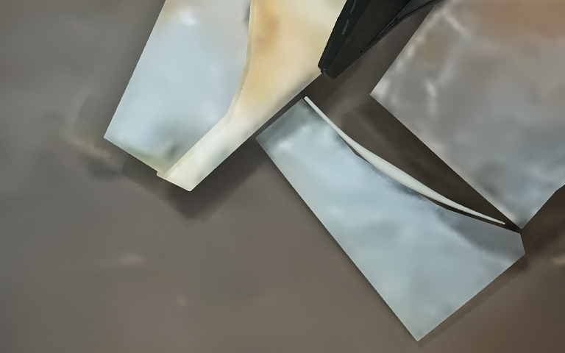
the point at (491, 167) z distance from camera: 0.47 meters.
camera range to the point at (207, 121): 0.46 meters.
straight-line distance the point at (332, 158) to the point at (371, 248): 0.03 meters.
the point at (307, 193) depth from viewpoint: 0.47 meters.
